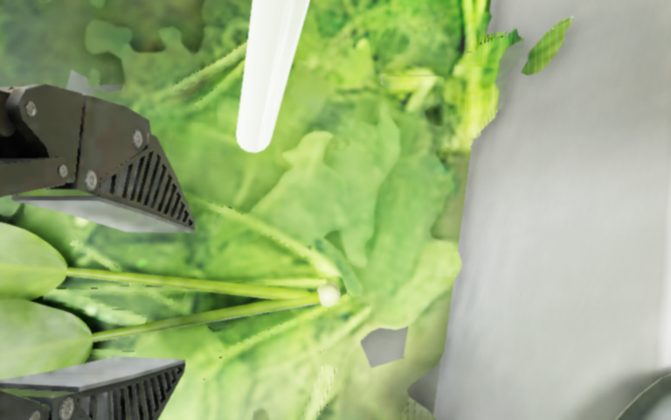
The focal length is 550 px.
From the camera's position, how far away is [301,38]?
25.7cm

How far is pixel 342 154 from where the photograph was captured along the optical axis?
0.242 m

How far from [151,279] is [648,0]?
0.196 m

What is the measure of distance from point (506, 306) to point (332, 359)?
0.257 ft

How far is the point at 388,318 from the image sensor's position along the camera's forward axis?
0.243m

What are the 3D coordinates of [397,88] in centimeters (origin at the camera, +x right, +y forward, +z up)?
(2.9, 25.8, 5.7)

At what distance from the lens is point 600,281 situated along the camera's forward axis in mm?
151

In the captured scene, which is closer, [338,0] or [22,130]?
[22,130]

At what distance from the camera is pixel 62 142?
0.126m

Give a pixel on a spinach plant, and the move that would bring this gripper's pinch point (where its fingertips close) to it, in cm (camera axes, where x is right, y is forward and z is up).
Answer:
(22,321), offset (-5.2, 0.3, -1.1)

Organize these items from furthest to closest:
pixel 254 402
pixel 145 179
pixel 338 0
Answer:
1. pixel 338 0
2. pixel 254 402
3. pixel 145 179

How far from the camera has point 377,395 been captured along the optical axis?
0.242 m

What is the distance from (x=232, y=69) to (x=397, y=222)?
10.2 cm

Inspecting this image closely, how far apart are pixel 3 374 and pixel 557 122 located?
223mm

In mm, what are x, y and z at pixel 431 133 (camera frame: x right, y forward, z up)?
(45, 258, 36)

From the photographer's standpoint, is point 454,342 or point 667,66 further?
point 454,342

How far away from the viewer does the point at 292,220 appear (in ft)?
0.753

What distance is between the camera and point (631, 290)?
5.45 inches
